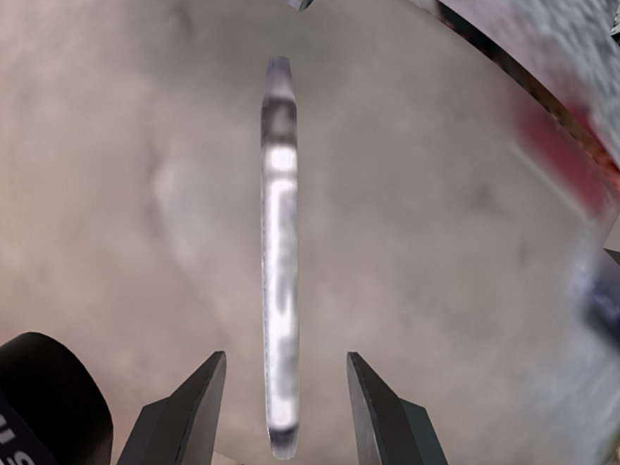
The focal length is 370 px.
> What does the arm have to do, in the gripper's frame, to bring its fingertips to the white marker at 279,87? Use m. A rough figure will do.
0.00 m to the left, then 0.08 m up, then 0.01 m forward
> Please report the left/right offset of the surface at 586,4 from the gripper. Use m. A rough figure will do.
0.11 m to the right
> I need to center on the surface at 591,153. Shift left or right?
Right
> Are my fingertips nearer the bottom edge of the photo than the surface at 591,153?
Yes
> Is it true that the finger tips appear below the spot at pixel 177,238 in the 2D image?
Yes
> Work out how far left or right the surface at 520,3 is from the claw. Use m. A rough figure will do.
0.08 m to the right
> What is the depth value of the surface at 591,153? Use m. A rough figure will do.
0.10 m
